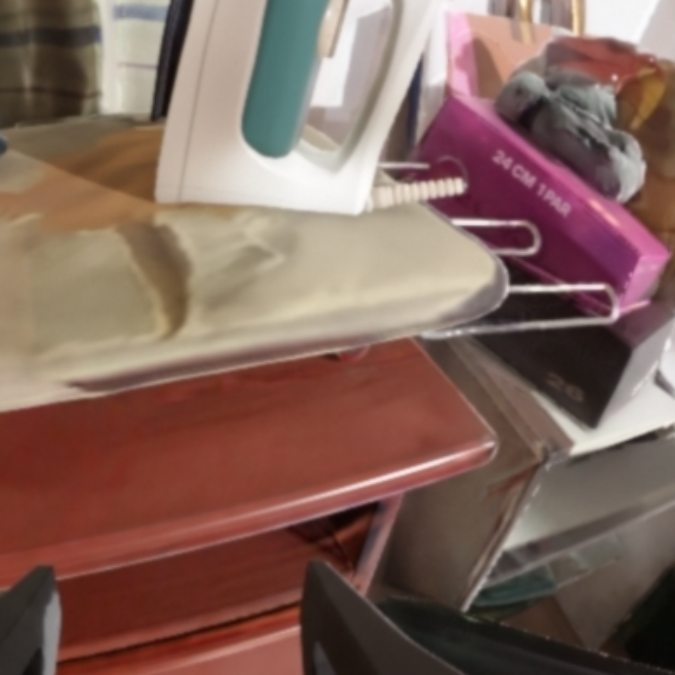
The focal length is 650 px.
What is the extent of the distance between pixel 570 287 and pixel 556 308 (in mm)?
99

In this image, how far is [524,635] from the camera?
2.405 ft

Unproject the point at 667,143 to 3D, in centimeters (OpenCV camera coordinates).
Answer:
(35.2, -19.8, 61.1)

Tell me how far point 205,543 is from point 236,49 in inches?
9.26

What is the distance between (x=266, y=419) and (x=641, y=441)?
827mm

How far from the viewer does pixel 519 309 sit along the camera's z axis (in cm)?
64.6

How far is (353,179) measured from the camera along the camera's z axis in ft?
1.183

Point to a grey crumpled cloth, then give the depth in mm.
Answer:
[590, 141], 567 mm

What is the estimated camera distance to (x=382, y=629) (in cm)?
8.1

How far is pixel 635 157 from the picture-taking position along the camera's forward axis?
58.7cm

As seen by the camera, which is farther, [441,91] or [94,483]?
[441,91]

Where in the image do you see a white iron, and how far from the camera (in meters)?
(259, 4), 0.294 meters

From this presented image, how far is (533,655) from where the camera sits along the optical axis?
2.346 feet

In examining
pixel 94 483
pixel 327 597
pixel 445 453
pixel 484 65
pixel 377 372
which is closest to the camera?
pixel 327 597

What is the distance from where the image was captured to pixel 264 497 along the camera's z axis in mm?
258

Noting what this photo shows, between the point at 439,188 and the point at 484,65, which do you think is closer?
the point at 439,188

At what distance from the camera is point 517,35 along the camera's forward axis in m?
0.776

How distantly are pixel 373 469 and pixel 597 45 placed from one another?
1.815 ft

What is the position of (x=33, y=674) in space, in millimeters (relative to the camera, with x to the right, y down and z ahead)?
(-47, 55, 88)
